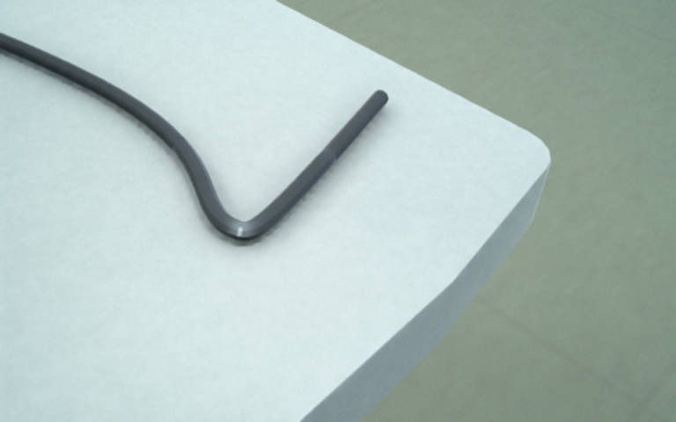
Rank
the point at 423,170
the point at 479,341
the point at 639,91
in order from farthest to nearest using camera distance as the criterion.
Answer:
the point at 639,91
the point at 479,341
the point at 423,170

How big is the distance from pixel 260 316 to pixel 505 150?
3.73 inches

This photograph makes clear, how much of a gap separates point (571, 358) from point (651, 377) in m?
0.11

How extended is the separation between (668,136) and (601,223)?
0.34 meters

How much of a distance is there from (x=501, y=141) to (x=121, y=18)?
137mm

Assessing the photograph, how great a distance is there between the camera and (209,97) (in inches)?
9.51

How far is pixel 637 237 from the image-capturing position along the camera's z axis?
1334 mm

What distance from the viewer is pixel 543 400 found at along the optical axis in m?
1.07

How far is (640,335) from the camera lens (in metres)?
1.17

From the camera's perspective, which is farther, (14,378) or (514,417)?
(514,417)

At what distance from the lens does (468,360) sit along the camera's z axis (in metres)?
1.12

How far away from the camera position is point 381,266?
193 millimetres

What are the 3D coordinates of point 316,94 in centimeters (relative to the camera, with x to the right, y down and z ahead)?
(-0.7, -3.6, 24.7)

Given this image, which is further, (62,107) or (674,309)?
(674,309)

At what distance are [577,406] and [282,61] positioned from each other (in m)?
0.94

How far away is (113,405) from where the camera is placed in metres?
0.16

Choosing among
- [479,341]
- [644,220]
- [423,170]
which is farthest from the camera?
[644,220]

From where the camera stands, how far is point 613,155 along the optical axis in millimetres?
1504

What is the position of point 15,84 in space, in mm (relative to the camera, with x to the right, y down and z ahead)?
(-97, -38, 239)

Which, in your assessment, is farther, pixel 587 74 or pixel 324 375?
pixel 587 74

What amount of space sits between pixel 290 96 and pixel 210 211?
0.06 m

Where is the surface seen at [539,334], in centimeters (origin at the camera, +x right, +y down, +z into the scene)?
(29.5, 18.1, 116.1)

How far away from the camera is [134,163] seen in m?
0.22
